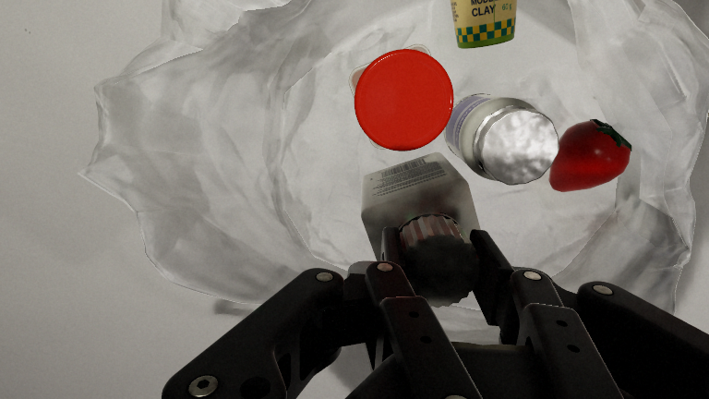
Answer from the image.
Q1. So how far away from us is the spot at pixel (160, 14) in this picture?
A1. Estimated at 265 millimetres.

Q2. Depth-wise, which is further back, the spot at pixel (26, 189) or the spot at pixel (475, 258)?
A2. The spot at pixel (26, 189), by depth.

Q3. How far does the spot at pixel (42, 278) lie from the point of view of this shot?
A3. Its depth is about 329 millimetres.

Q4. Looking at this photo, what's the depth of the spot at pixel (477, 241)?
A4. Close to 155 millimetres.

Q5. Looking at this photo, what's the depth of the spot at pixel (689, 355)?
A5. Its depth is about 93 millimetres.

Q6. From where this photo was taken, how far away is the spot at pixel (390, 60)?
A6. It's 166 millimetres away.

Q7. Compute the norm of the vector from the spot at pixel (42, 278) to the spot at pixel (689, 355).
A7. Somewhere around 413 millimetres.

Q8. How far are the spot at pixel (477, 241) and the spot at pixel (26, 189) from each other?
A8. I'd say 339 millimetres.

